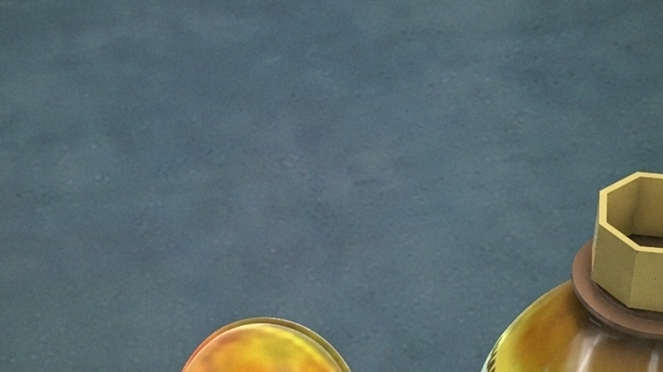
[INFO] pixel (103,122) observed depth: 95.5 cm
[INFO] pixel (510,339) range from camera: 59.5 cm
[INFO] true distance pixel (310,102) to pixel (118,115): 6.3 cm
